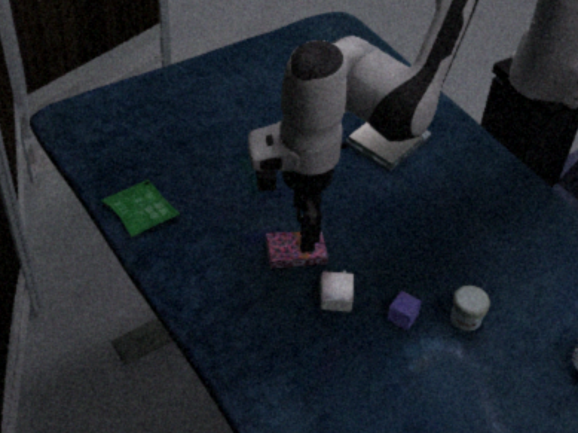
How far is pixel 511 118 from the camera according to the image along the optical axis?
176.6cm

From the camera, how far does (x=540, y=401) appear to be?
1.27 meters

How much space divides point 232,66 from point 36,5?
0.68m

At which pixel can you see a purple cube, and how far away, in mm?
(404,307), 1331 mm

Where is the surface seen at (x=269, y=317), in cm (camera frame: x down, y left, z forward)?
(15.3, 2.9, 135.1)

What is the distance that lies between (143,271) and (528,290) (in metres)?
0.61

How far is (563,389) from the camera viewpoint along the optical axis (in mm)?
1289

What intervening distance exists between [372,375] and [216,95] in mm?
661

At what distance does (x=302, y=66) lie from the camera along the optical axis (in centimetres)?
113.7

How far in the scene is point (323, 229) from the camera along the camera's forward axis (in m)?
1.47

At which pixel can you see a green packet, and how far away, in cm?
(141, 212), 147.2 cm

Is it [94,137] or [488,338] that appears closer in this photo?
[488,338]

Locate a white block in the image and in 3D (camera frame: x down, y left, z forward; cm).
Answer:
(338, 295), at (12.0, -7.5, 135.1)

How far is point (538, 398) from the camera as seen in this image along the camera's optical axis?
1.28m

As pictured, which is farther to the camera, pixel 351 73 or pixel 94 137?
pixel 94 137

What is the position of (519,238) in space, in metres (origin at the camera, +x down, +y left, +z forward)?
(0.038, -0.389, 1.478)

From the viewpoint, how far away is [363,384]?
4.199 ft

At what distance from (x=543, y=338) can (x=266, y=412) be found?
1.445ft

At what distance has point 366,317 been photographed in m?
1.36
